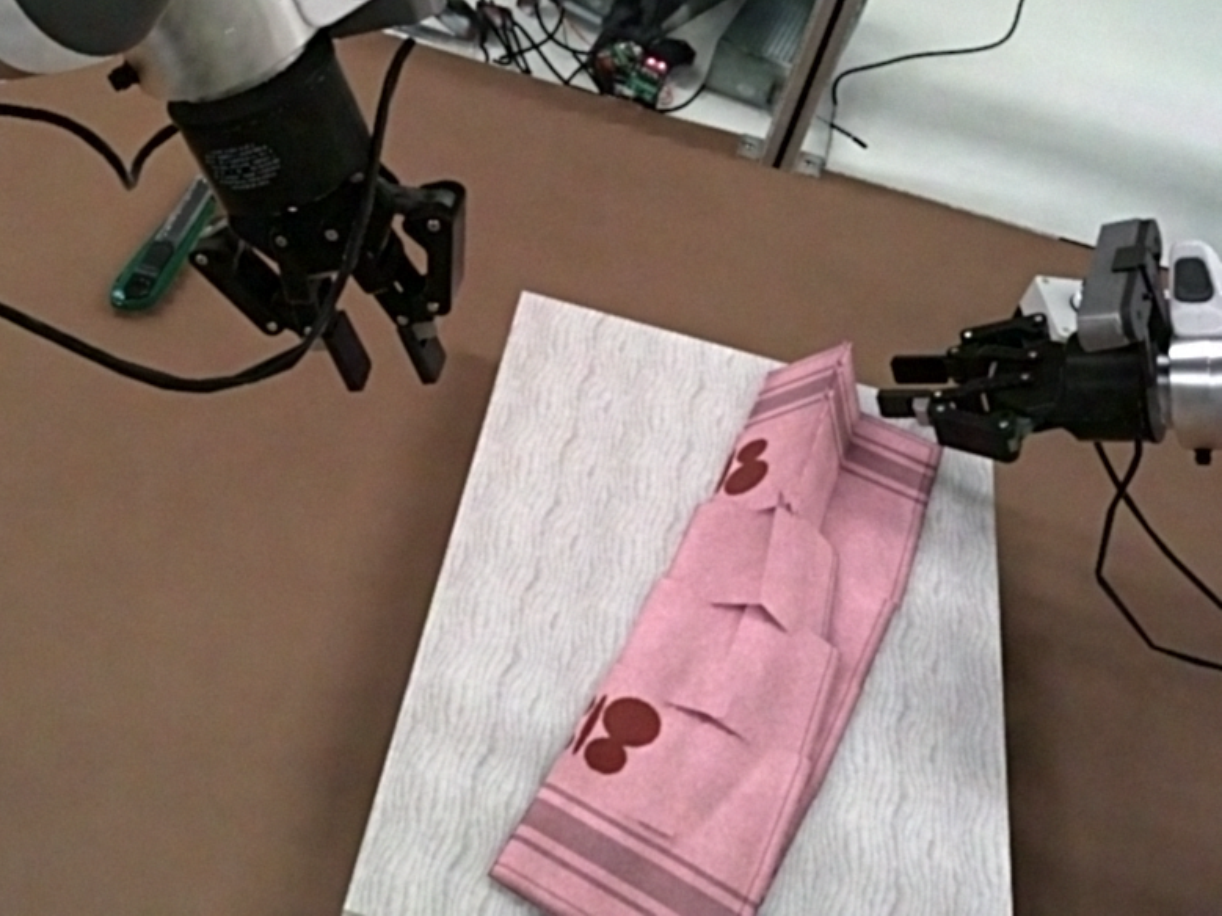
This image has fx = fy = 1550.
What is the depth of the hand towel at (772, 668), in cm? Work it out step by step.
Physical size ≈ 14.0 cm
Edges: (647, 598), (852, 713)
Apparent size = √((852 − 647)² + (713 − 598)²) = 235 px
Distance from the camera = focal length × physical size / apparent size = 1550 × 14.0 / 235 = 92.3 cm
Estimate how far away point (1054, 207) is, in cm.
148.9
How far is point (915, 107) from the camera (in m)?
1.576
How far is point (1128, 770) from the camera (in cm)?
103.8
